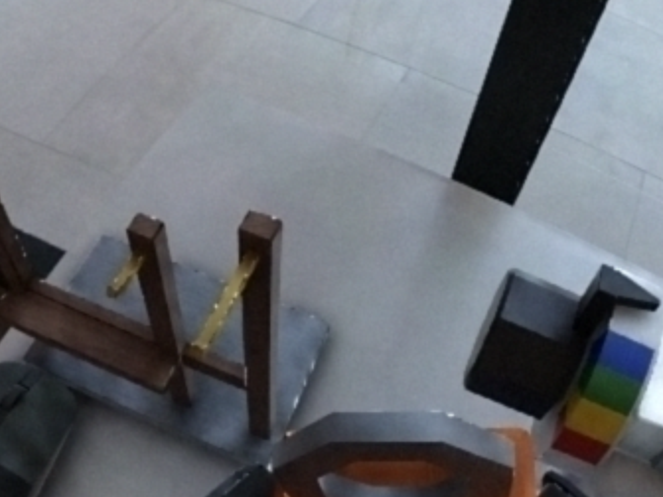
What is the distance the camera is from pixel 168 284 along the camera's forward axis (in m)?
0.286

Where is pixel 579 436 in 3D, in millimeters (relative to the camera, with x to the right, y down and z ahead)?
(67, 51, 186)

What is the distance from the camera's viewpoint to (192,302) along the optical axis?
16.44 inches

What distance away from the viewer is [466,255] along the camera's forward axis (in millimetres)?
468

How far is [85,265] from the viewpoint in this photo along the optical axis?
1.400ft

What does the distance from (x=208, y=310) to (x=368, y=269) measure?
0.104m

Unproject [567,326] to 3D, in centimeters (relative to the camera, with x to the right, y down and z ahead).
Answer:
(6.7, 2.1, 19.8)

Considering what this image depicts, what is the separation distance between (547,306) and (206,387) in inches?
9.26

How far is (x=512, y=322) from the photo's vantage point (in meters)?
0.197

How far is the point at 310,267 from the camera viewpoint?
453 millimetres

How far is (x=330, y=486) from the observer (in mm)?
95

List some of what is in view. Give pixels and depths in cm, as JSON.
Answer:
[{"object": "black mouse", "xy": [2, 444], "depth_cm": 33.4}, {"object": "rack", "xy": [229, 342], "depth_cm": 40.5}]

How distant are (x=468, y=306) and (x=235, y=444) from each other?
169 millimetres

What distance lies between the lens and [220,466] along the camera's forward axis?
37.6 cm
